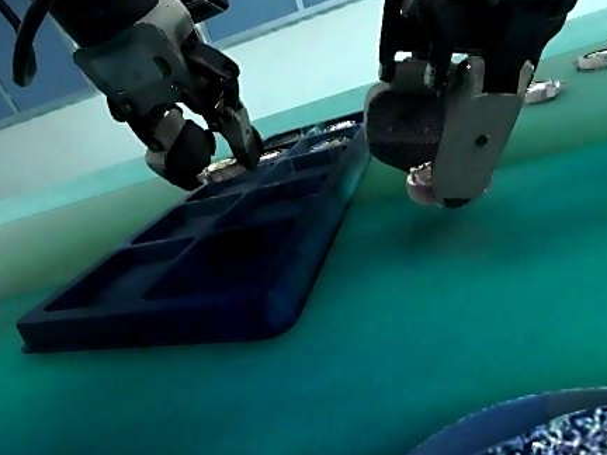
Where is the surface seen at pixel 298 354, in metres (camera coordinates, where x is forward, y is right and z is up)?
(0.133, -0.001, -0.045)

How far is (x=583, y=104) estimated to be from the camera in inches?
10.27

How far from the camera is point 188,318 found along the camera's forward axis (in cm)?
15.9

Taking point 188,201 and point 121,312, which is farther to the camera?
point 188,201

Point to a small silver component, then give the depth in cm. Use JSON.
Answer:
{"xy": [226, 169], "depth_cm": 30.2}

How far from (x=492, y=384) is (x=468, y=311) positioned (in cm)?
3.0

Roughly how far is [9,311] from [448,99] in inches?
12.04

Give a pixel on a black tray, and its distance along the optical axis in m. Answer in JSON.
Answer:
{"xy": [187, 288], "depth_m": 0.204}

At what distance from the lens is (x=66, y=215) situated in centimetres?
53.2

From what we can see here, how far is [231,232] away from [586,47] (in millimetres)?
481

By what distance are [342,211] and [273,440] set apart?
0.480ft

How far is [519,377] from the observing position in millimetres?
94

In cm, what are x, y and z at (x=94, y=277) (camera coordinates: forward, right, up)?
(23.9, -12.5, -3.1)

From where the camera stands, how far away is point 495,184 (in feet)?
0.64

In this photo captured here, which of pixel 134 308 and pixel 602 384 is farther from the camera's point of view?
pixel 134 308

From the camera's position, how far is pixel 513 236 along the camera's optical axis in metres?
0.15

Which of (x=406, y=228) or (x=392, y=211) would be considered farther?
(x=392, y=211)

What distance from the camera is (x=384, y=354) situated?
0.12m

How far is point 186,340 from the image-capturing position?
163mm
